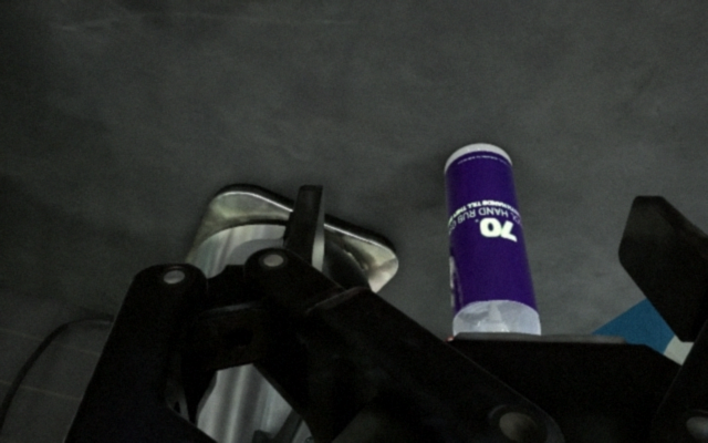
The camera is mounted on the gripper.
As far as I can tell, the point at [100, 195] is 17.8 inches from the camera.
The z-distance from the camera to the point at [116, 94] is 14.8 inches.
The camera sees the purple bottle at [498, 278] at a depth of 11.9 inches.
Checking the black cable at [25, 370] against the point at [485, 294], the farther from the camera turns out to be the black cable at [25, 370].
Seen from the camera, the point at [649, 336] lies at a depth of 37.8 inches.
The point at [59, 187] is farther from the camera than the point at [621, 58] by 4.6 inches.
A straight line from the point at [485, 294] to the point at [59, 187] would be 13.8 inches long.
